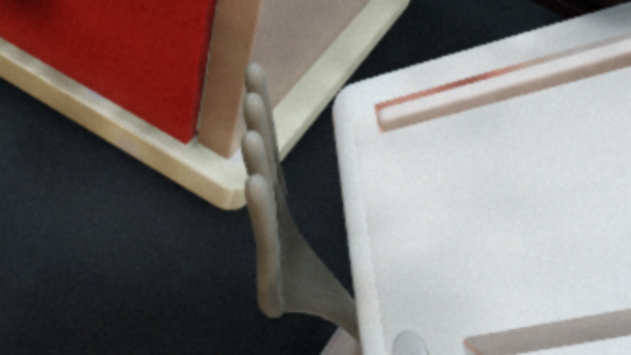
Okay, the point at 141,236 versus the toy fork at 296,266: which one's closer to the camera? toy fork at 296,266
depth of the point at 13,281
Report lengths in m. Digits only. 0.154
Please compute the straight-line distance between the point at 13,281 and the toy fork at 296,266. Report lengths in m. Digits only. 0.101
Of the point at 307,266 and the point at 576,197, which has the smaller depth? point at 576,197
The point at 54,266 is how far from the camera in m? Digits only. 0.159
